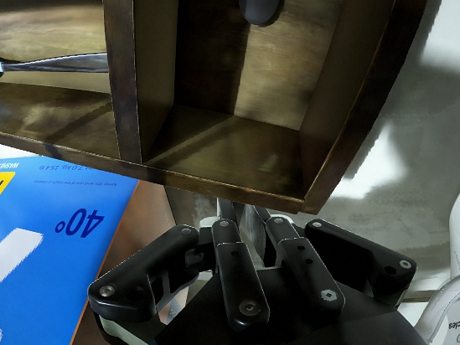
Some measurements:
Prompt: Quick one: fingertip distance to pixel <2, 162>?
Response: 199 mm

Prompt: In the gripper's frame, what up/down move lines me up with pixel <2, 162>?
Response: up 23 mm

